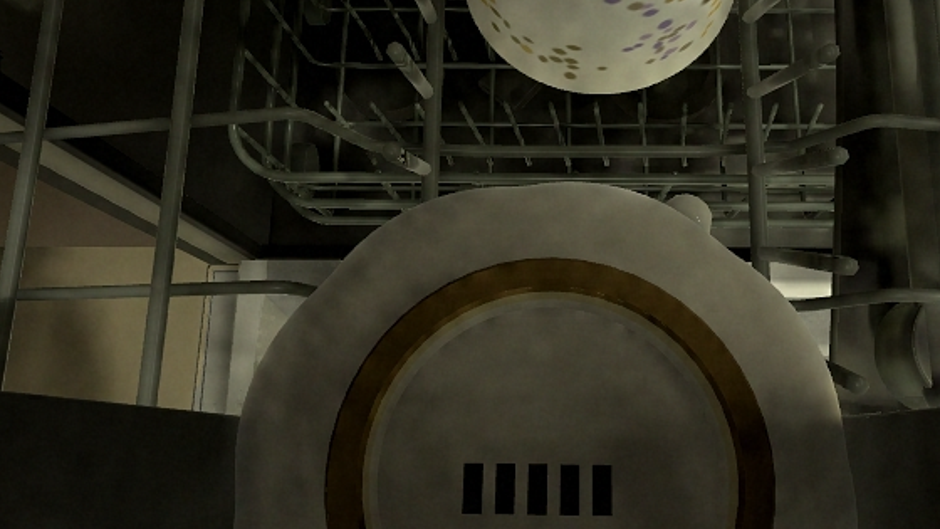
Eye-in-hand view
> how far do I still have to push forward to be even with the grey dishwasher rack at 935,163
7.8 cm
> The grey dishwasher rack at 935,163 sideways from the fingers: how far?
8.7 cm right
> Using the camera on my hand, how far up or down is the grey dishwasher rack at 935,163 from where I point?
0.8 cm up
